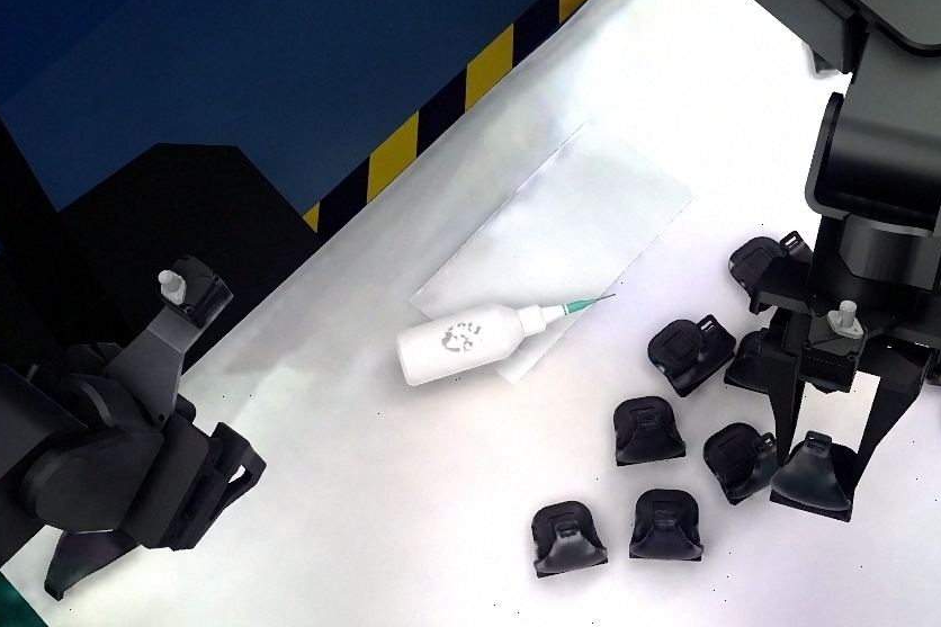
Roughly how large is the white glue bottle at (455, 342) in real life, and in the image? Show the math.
Actual size ≈ 7.8 cm
Edges: (399, 360), (521, 323)
Size in the image = √((521 - 399)² + (360 - 323)²) = 127 px
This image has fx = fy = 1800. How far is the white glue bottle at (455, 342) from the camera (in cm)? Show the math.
Depth = focal length · actual size / size in the image = 1800 · 7.8 / 127 = 110.6 cm
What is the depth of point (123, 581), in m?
1.080
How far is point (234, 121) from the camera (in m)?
2.219
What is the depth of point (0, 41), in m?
2.310
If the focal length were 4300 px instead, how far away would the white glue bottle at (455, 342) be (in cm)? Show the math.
Depth = focal length · actual size / size in the image = 4300 · 7.8 / 127 = 264.1 cm
